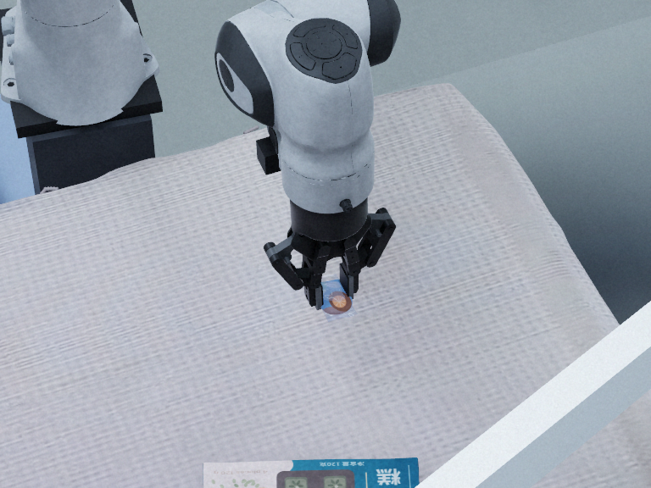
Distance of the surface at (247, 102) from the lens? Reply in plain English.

6.2 feet from the camera.

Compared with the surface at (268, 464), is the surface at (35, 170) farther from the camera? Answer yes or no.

Yes

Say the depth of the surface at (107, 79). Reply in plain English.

About 7.6 feet from the camera.

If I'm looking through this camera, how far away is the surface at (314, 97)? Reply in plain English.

Its depth is about 5.9 feet.

